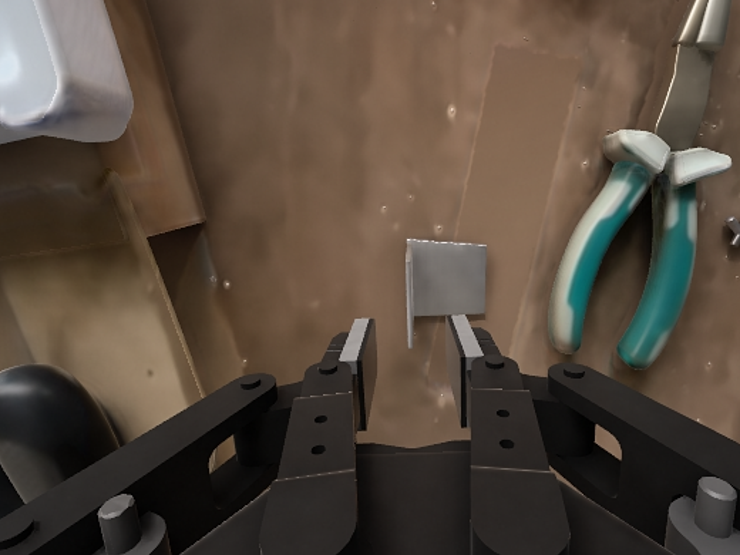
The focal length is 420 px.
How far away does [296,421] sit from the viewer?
8.2cm

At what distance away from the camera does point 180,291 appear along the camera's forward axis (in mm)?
230

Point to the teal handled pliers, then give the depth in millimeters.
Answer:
(709,20), 160 millimeters

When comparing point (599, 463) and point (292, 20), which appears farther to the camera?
point (292, 20)

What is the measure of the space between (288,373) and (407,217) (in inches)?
4.21

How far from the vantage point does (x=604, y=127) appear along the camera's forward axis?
0.626 ft

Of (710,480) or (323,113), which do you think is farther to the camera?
(323,113)

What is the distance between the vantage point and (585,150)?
19.4cm

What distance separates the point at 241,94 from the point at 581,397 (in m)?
0.19

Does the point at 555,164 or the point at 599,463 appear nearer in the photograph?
the point at 599,463

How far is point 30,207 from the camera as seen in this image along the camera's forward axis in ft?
0.53

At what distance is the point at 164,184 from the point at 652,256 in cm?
22.9

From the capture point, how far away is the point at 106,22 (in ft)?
0.46

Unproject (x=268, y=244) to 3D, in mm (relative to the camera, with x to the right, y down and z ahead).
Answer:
(-51, -17, 219)

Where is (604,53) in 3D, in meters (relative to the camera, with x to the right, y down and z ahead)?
(0.108, -0.103, 0.183)

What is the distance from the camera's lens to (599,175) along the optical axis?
19.7 cm

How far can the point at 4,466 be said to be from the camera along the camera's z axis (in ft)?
0.52

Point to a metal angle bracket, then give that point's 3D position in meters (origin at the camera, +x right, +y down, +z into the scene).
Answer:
(458, 286), at (0.046, 0.005, 0.213)

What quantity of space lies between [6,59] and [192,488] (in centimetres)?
12.3
